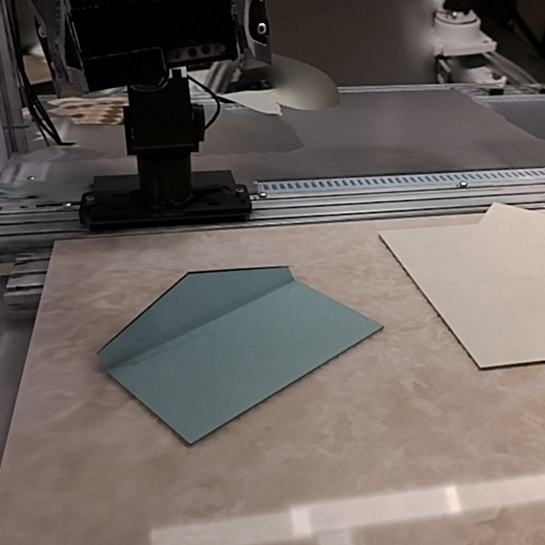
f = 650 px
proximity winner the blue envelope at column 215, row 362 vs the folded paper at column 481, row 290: the blue envelope
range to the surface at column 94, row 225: 76.1 centimetres
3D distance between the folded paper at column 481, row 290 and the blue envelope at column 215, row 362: 28.3 centimetres
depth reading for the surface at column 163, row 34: 42.3 centimetres
